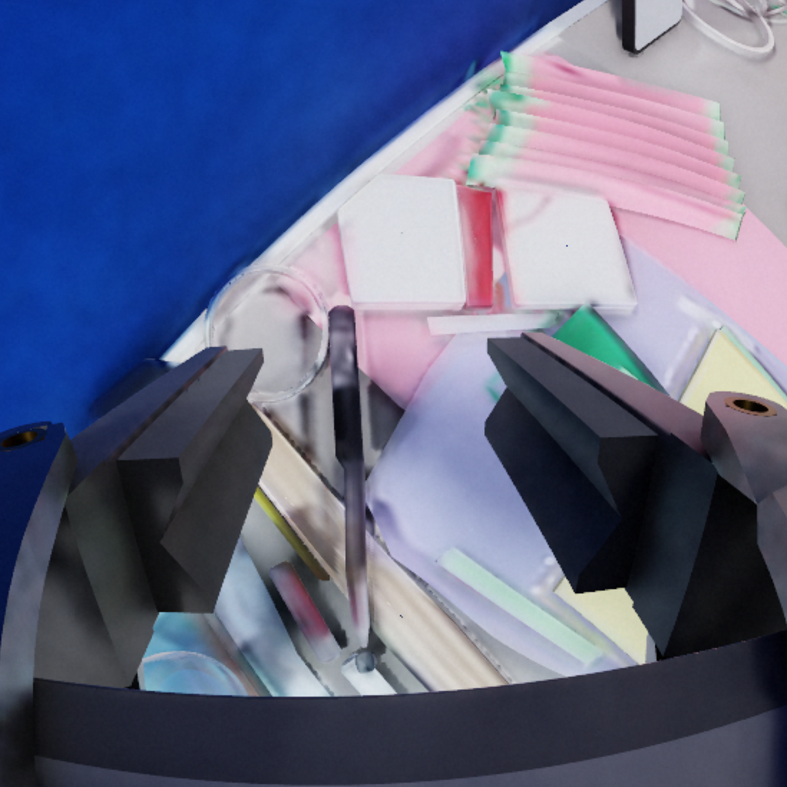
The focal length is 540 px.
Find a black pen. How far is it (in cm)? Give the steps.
Location: (351, 406)
Opposite edges: (340, 305), (362, 646)
Span in pixels = √((362 − 340)² + (646 − 305)²) = 342 px
Physical span ≈ 13.5 cm
Distance = focal length × physical span / span in pixels = 540 × 13.5 / 342 = 21.3 cm
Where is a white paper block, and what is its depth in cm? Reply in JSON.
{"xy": [400, 214], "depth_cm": 21.5}
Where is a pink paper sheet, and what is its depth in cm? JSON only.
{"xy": [773, 285], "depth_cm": 21.6}
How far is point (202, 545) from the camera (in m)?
0.067
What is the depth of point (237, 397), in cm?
8.3
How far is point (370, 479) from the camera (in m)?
0.213
